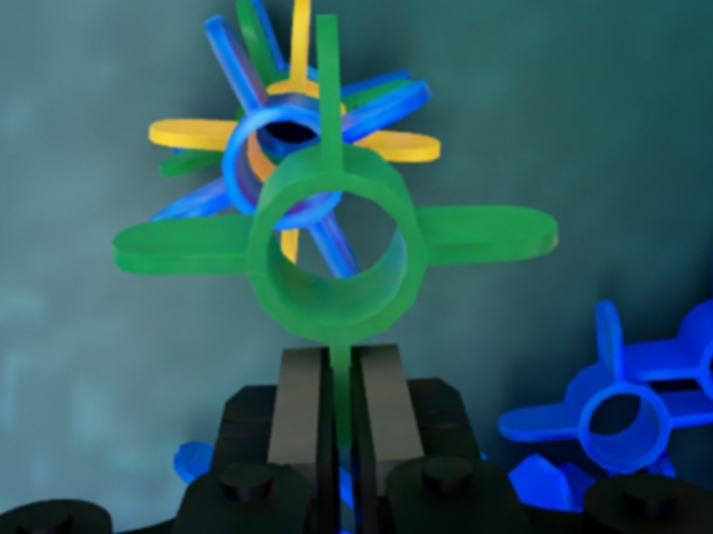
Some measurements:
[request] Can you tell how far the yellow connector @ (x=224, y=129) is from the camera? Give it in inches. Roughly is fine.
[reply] Maybe 9 in.
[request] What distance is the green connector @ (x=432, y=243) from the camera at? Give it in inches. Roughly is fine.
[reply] The depth is 6 in.
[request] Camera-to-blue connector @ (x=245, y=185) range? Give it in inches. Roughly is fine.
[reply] Approximately 8 in.
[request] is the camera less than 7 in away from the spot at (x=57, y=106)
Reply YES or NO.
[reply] NO
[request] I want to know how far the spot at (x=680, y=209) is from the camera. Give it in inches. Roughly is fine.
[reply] Close to 11 in.
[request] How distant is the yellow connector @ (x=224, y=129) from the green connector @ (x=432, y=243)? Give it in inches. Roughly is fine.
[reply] approx 4 in
